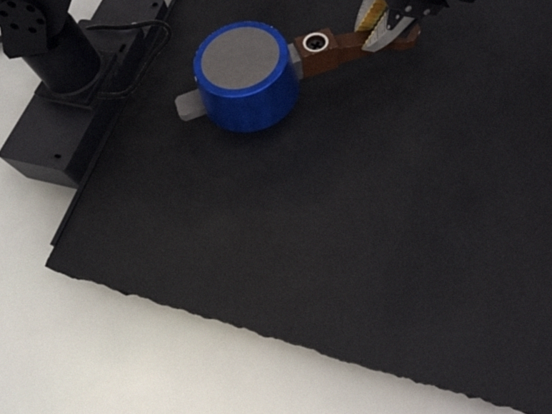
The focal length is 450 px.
The direct distance between the handle @ (343, 46) and the milk pan @ (263, 76) works out to 91 mm.
The actual distance between the spot at (66, 320) and the spot at (378, 196) is close to 315 mm.
In the comparison between the spot at (363, 364) and the handle @ (343, 46), the closer to the camera is the spot at (363, 364).
Measured point to point, the spot at (335, 119) and the spot at (363, 364) are 230 mm apart.
The camera sees the milk pan @ (263, 76) at a depth of 396 mm.
The camera depth at the spot at (68, 402) is 394 mm.
